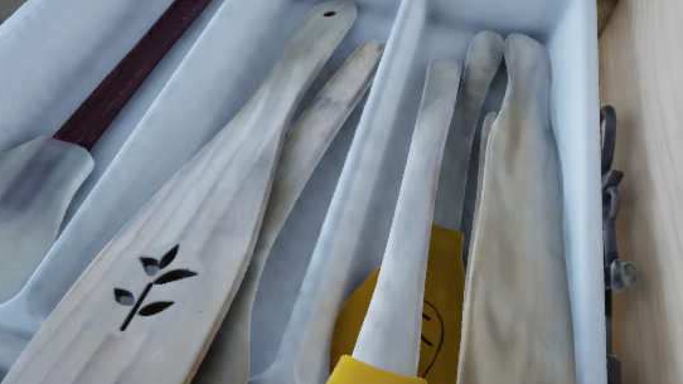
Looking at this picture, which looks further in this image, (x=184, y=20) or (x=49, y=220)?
(x=184, y=20)

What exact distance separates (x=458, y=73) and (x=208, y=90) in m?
0.134

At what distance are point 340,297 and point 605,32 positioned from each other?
255 millimetres

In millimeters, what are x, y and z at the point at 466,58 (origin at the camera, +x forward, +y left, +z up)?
(312, -73, 78)

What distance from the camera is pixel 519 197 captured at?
213 mm

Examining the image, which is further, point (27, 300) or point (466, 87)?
point (466, 87)

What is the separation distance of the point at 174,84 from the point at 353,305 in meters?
0.128

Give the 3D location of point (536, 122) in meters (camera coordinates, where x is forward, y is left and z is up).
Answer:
(0.259, -0.094, 0.034)

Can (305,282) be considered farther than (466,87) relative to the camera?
No

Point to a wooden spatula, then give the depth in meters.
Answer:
[144,370], 0.147 meters

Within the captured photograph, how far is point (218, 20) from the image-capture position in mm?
275

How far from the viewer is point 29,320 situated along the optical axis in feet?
0.567

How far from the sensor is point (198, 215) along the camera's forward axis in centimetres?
19.5

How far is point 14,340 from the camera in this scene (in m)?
0.174

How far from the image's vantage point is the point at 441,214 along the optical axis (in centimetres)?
24.0

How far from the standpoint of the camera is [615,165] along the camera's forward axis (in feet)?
0.891

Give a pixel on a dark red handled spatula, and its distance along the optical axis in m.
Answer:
[47, 181], 0.247 m

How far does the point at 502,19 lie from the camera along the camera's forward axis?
13.23 inches

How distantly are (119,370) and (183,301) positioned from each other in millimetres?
26

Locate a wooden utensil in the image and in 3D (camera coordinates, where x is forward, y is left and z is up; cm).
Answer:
[522, 300], at (17.6, -6.0, -3.6)
